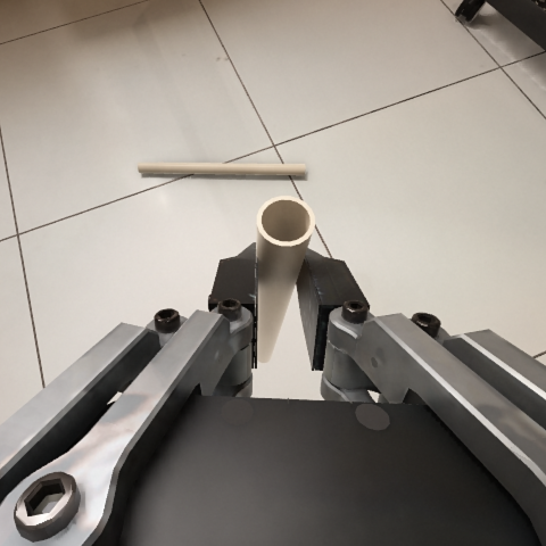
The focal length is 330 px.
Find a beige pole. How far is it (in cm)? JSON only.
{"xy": [299, 171], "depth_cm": 47.6}
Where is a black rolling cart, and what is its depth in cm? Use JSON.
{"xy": [532, 14], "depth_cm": 48.2}
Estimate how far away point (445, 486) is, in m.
0.038
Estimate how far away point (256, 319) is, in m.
0.080
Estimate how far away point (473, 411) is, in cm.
4.0
